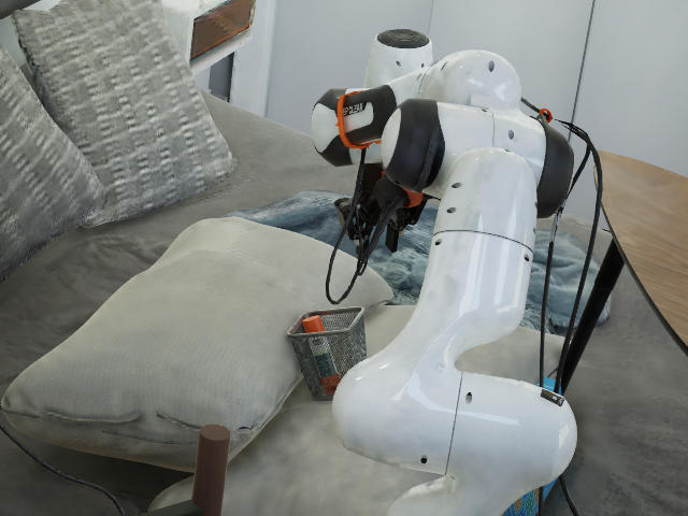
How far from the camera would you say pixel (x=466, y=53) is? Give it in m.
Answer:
2.56m
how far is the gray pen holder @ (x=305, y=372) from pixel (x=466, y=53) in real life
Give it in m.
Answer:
0.80m
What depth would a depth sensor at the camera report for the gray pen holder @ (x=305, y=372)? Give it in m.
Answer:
3.24m
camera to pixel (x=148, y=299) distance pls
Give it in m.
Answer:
3.25m
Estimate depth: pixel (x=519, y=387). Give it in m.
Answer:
2.33m
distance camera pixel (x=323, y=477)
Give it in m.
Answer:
3.04m
